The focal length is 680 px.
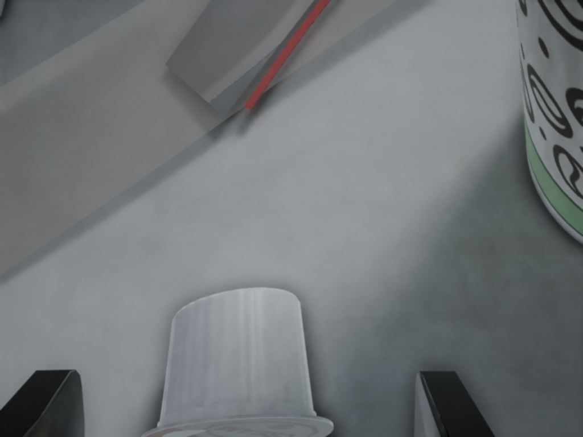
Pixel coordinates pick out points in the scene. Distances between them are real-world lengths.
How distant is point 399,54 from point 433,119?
19 mm

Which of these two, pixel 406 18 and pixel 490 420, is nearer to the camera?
pixel 490 420

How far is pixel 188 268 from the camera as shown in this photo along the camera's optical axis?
160 millimetres

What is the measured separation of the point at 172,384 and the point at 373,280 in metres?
0.049

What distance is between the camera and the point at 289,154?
0.530 ft

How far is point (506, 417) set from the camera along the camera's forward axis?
0.135 meters

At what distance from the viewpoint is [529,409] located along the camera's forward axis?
0.135 meters

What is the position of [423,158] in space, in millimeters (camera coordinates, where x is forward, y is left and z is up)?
(154, -30, 14)

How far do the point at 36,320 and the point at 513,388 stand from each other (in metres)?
0.111

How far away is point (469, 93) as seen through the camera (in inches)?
6.11

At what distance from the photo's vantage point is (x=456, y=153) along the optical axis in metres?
0.152

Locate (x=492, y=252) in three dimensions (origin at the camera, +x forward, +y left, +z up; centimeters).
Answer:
(14.5, -4.3, -0.7)

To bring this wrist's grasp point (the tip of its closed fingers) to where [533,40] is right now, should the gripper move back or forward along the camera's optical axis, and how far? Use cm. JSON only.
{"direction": "back", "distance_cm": 3.3}

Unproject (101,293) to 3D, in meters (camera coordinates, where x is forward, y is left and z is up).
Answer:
(0.163, 0.046, -0.018)

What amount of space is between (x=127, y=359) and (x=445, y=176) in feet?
0.276

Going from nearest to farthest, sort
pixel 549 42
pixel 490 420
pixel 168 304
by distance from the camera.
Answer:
pixel 549 42
pixel 490 420
pixel 168 304

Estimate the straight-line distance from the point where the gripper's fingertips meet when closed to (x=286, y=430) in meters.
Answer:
0.013

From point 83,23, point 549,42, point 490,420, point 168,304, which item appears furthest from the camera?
point 83,23

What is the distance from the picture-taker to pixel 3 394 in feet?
0.532

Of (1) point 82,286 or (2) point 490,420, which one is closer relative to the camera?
(2) point 490,420

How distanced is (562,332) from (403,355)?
3.2 cm

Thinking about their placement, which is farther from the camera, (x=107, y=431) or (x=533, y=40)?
(x=107, y=431)

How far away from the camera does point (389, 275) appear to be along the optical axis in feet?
0.487

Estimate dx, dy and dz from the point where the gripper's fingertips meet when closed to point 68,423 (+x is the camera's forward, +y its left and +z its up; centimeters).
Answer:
(-1.3, 2.7, 0.2)

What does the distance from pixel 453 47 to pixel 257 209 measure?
2.35 inches

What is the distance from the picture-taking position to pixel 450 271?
14.6 cm

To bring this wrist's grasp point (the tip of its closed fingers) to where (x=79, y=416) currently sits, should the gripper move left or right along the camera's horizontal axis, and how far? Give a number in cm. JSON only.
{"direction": "left", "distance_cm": 2.7}
